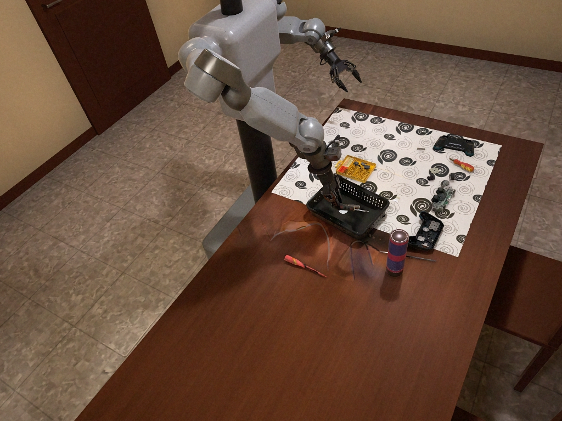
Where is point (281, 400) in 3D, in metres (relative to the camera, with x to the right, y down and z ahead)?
(0.002, 0.508, 1.155)

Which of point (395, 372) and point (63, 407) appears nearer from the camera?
point (395, 372)

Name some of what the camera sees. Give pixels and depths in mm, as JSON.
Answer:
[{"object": "black controller back shell", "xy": [463, 146], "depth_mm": 1727}, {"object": "controller circuit board", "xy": [437, 204], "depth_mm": 1529}, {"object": "spray can", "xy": [398, 264], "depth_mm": 1318}, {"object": "yellow bit case", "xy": [362, 176], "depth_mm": 1688}]

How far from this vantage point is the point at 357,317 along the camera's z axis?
4.247 feet

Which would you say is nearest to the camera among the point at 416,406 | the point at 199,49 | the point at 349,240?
the point at 416,406

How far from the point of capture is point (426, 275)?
1.36 metres

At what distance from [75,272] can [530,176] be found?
2385mm

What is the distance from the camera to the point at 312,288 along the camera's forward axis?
54.25 inches

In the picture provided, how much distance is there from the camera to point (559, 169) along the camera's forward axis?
2675 millimetres

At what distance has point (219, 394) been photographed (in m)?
1.19

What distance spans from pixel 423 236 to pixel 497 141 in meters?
0.61

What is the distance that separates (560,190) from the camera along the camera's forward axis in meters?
2.56

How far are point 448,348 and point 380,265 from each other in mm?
323

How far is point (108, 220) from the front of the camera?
281.1cm

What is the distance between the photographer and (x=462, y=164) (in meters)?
1.65

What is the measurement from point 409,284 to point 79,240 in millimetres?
2151

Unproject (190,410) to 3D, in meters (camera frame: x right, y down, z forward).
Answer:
(-0.244, 0.538, 1.166)

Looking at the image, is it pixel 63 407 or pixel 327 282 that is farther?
pixel 63 407
